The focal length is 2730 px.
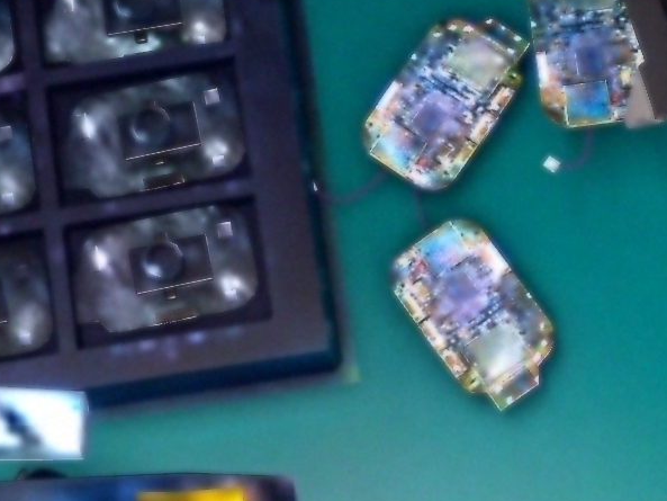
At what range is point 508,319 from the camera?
96.0 cm

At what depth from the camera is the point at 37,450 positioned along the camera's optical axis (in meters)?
0.632

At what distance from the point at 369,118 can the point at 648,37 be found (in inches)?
5.69

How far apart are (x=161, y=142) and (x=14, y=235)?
63 millimetres

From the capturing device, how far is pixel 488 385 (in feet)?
3.127

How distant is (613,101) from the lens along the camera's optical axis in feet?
3.105

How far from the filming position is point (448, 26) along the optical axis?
0.985 metres

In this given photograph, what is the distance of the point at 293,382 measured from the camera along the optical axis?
3.198 ft

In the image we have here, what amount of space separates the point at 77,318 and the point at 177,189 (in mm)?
57

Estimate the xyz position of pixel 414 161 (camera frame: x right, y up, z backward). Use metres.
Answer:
(0.029, 0.032, -0.974)

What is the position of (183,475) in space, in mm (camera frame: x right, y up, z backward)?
(-34, -52, -630)

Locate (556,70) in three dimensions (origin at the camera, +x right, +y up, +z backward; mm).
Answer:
(78, 63, -950)

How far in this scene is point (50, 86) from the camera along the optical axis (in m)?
0.977

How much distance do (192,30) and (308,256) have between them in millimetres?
95

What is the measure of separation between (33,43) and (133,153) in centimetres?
5.6

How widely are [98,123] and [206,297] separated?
0.075m

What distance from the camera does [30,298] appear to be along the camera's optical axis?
3.166 ft

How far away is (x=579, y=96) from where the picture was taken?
94.6 centimetres
